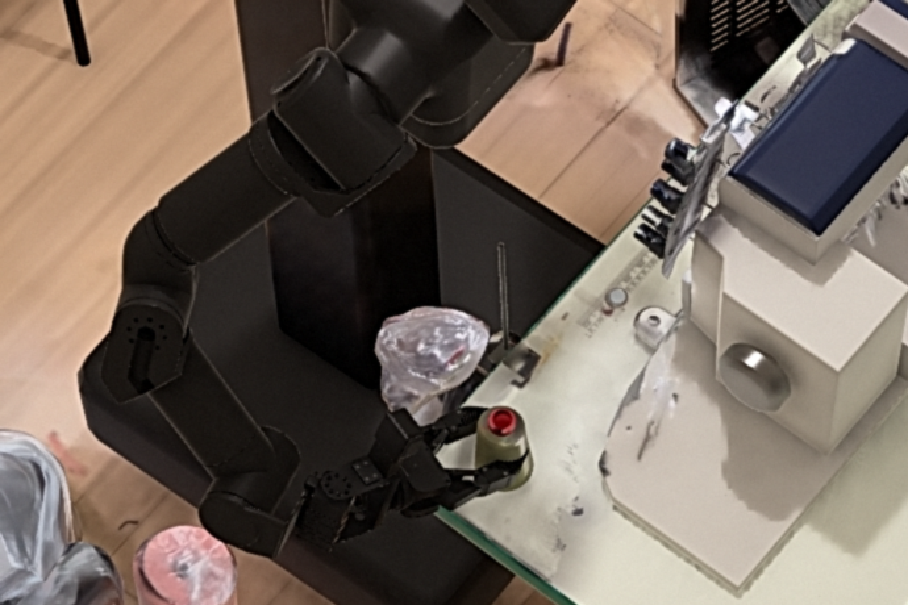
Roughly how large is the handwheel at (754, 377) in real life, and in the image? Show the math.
Actual size ≈ 8.6 cm
Opposite edges: (724, 352), (784, 402)
Apparent size = √((784 − 724)² + (402 − 352)²) = 78 px
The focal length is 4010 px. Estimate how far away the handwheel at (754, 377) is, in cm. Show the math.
Distance from the camera = focal length × actual size / apparent size = 4010 × 8.6 / 78 = 442.1 cm
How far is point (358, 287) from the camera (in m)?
4.857
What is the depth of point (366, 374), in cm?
506.8
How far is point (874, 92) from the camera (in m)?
4.424
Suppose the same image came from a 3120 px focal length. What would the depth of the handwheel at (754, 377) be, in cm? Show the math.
Distance from the camera = focal length × actual size / apparent size = 3120 × 8.6 / 78 = 344.0 cm
